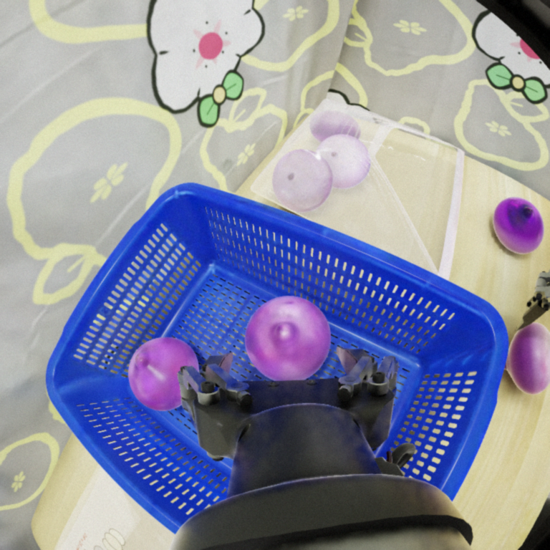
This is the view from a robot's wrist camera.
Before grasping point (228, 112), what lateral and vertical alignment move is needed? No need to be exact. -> Left by 7 cm and up by 29 cm
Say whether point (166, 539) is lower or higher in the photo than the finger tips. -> Lower
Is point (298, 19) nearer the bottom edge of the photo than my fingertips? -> No
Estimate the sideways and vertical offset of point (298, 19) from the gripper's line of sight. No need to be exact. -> Right by 3 cm and up by 44 cm
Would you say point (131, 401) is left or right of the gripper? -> Left
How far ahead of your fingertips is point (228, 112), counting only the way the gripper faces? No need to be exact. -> ~10 cm
